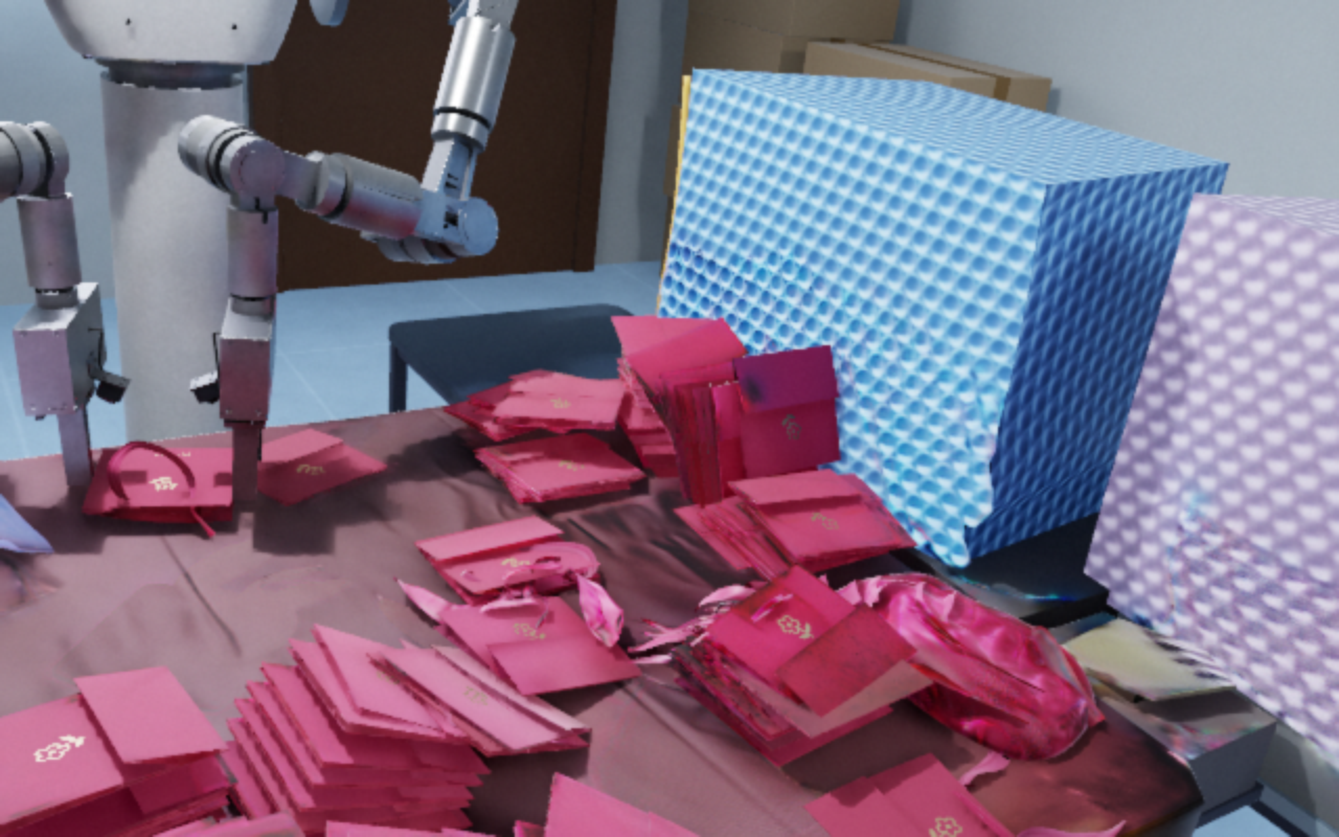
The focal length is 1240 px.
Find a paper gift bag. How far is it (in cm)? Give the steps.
Position in the image: (141, 488)
Edge pixels: (155, 523), (169, 448)
Size in the image = √((169 − 155)² + (523 − 448)²) = 76 px
Actual size ≈ 7.5 cm
Depth = focal length × actual size ÷ size in the image = 1240 × 7.5 ÷ 76 = 122.4 cm
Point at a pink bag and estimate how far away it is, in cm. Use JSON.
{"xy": [501, 561], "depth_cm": 122.2}
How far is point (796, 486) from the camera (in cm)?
133.4
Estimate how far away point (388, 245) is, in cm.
148.0
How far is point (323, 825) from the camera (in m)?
0.828
